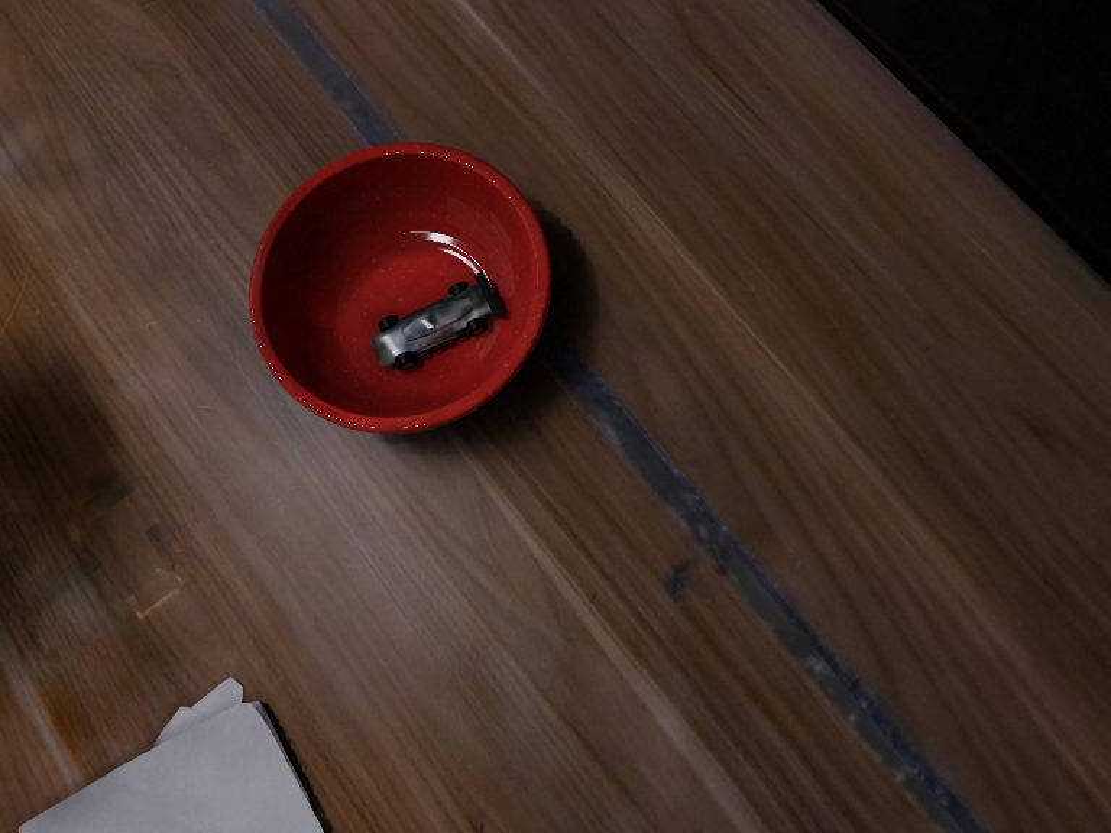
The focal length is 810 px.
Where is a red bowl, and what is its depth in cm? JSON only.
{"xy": [345, 253], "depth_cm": 48.6}
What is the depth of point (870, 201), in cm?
47.8
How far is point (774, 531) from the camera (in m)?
0.443
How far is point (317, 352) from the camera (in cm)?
46.9
